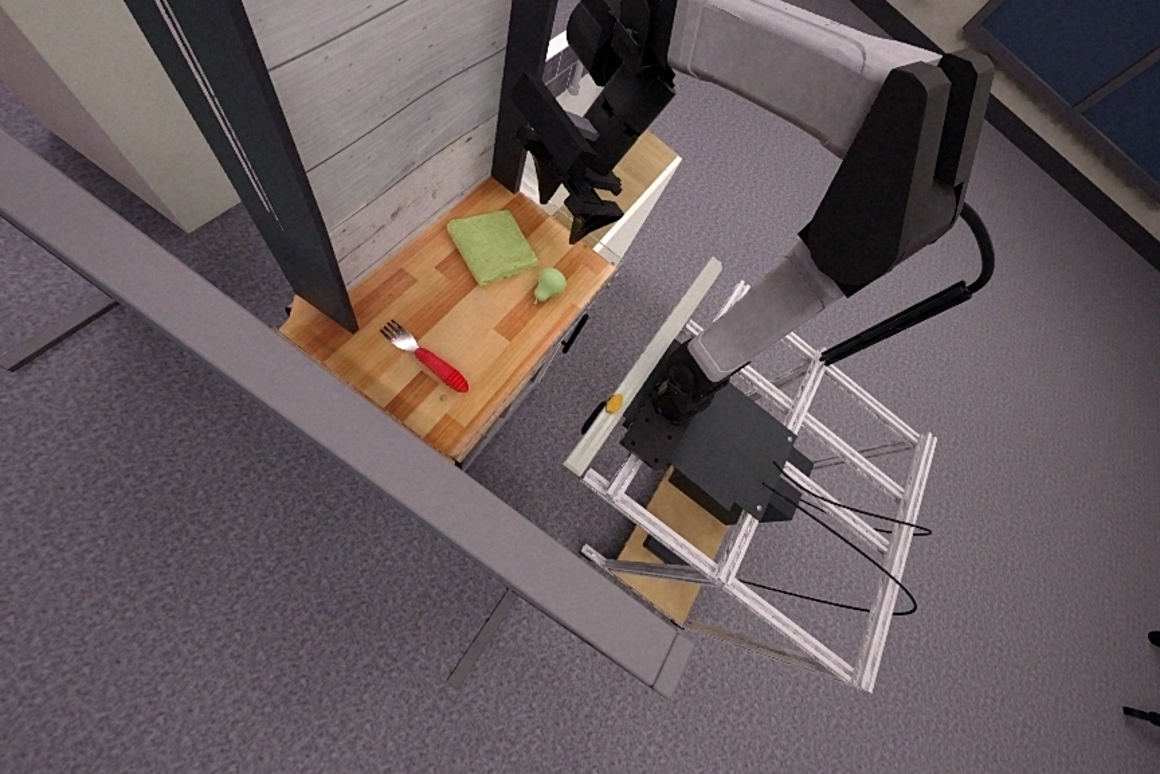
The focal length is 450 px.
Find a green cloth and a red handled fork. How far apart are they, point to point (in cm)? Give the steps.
Green cloth: pixel (488, 239), depth ~ 67.0 cm
Red handled fork: pixel (406, 344), depth ~ 58.9 cm
Difference across the image ~ 18.6 cm
Depth difference = 67.0 - 58.9 = 8.1 cm
Distance = sqrt(difference across the image**2 + depth difference**2) = sqrt(18.6**2 + 8.1**2) = 20.3 cm
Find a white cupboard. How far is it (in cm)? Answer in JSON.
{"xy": [633, 211], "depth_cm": 94.8}
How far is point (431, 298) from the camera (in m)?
0.622
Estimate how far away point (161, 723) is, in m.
0.827
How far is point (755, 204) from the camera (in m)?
1.808
